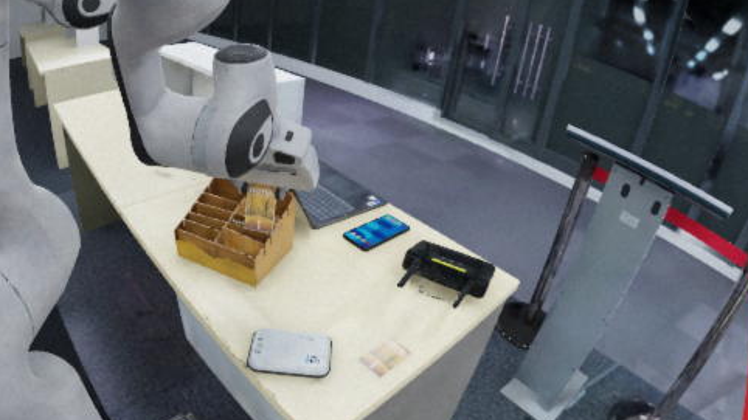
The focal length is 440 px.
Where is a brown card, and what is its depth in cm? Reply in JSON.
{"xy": [376, 361], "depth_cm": 71.6}
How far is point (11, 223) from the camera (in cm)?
22.5
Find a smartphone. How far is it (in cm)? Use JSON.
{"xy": [370, 231], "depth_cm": 103.5}
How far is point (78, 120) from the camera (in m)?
1.465
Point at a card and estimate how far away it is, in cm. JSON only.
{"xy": [266, 202], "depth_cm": 75.0}
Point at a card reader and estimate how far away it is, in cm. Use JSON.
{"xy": [309, 347], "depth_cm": 69.6}
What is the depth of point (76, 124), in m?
1.423
